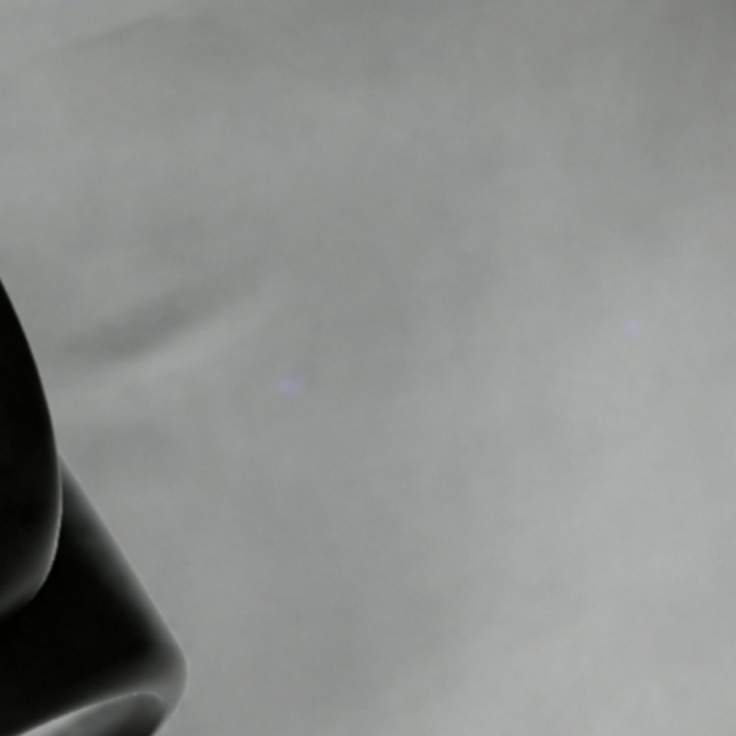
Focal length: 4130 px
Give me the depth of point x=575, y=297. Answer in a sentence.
From the lens, point x=575, y=297 is about 31.1 inches away.

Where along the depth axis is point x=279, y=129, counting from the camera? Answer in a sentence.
The distance between the lens and point x=279, y=129 is 33.8 inches.

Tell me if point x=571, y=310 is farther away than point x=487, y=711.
yes

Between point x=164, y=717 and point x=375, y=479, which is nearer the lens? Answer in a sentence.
Comparing how far point x=375, y=479 and point x=164, y=717 are from the camera, the nearer is point x=164, y=717.

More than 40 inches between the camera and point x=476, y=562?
no

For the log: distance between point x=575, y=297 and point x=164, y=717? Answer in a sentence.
Point x=575, y=297 and point x=164, y=717 sit about 9.9 inches from each other.

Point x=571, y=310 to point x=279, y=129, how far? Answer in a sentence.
The 3D distance between point x=571, y=310 and point x=279, y=129 comes to 3.9 inches.

